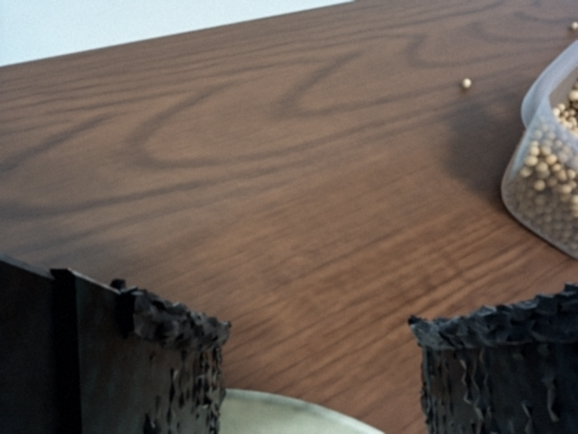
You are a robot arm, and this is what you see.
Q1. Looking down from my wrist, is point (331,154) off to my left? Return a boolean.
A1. False

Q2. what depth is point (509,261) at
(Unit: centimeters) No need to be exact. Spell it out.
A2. Twenty-eight centimetres

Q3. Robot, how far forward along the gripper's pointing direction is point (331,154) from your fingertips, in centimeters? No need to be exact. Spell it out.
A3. Twenty-three centimetres

